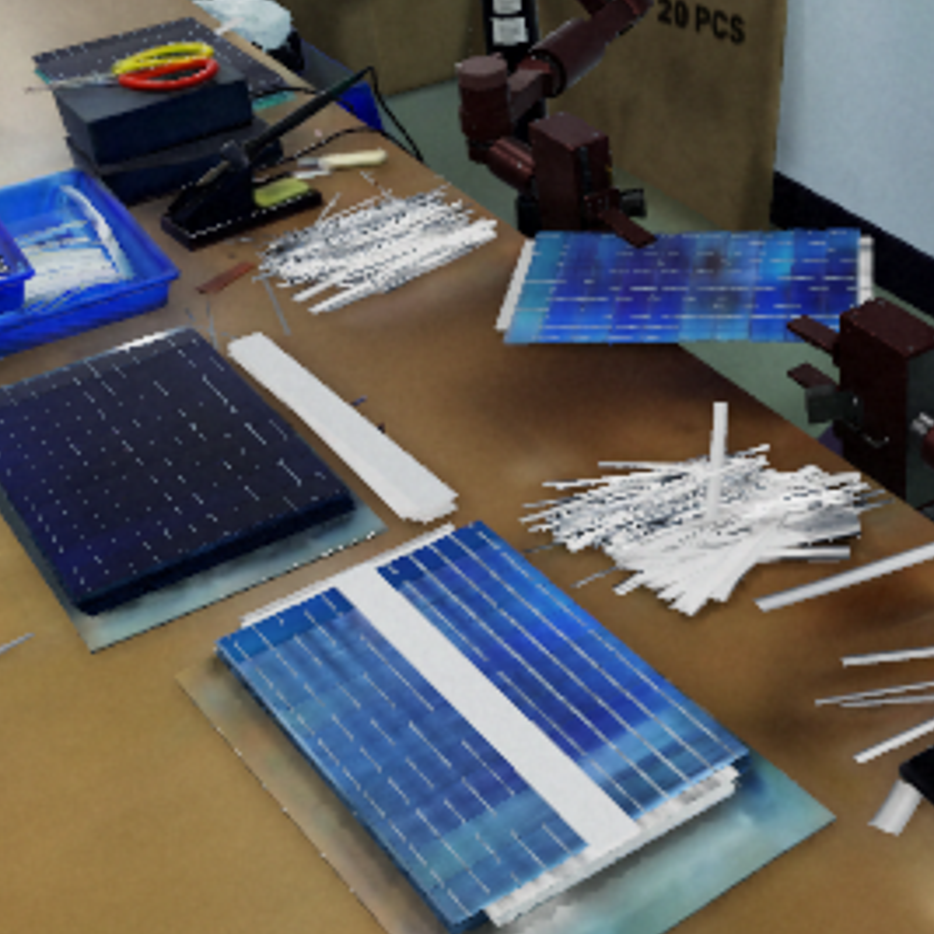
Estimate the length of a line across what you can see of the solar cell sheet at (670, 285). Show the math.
Real size ≈ 33.5 cm
Edges: (511, 285), (870, 285)
Size in pixels = 870 - 511 = 359 px
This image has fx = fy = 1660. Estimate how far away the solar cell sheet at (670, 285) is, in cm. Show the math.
Depth = focal length · real size / size in pixels = 1660 · 33.5 / 359 = 154.9 cm
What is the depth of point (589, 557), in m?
1.227
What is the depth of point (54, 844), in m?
1.020
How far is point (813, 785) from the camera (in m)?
1.035
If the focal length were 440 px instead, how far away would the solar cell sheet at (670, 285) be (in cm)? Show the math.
Depth = focal length · real size / size in pixels = 440 · 33.5 / 359 = 41.1 cm
